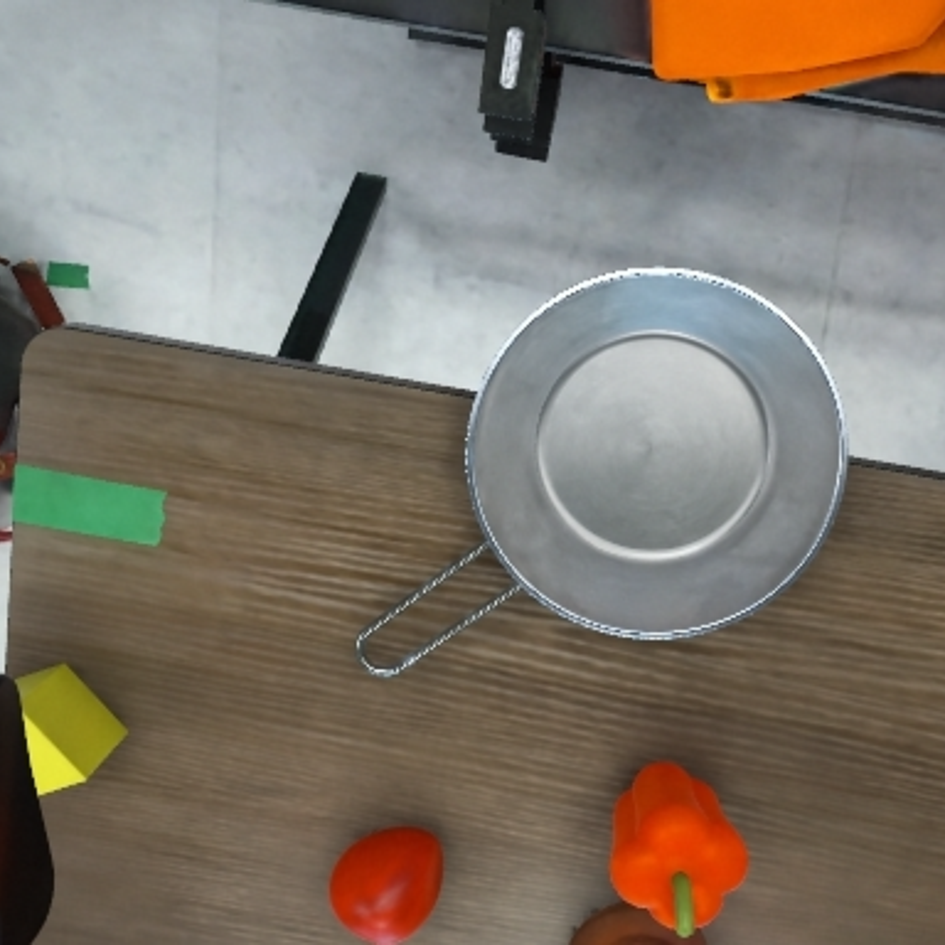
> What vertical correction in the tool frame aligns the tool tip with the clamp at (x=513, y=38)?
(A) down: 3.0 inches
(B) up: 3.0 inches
B
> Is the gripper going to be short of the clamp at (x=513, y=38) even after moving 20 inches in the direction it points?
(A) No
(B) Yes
A
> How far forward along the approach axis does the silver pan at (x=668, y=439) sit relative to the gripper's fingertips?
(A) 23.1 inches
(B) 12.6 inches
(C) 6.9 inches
B
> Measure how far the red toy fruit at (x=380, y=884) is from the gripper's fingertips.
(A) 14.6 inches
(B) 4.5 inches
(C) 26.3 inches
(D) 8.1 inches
A
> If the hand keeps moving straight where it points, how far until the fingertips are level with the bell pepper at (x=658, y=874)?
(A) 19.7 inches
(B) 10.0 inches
B
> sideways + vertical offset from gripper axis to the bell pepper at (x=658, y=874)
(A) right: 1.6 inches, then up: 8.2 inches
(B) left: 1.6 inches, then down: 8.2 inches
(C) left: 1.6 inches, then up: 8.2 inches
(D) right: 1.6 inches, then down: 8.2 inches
D
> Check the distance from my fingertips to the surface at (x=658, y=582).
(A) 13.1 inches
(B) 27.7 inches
A
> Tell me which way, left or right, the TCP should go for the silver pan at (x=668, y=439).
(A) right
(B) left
A
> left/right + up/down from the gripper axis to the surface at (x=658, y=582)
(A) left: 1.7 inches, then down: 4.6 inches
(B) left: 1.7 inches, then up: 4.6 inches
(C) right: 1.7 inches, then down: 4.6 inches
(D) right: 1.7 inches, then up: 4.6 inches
C
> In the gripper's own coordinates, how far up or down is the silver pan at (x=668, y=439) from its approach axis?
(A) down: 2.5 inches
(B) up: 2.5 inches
A
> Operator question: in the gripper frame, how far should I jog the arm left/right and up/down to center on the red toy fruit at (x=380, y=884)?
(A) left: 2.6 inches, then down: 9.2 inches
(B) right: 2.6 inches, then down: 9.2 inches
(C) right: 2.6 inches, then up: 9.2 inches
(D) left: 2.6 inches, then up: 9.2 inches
A
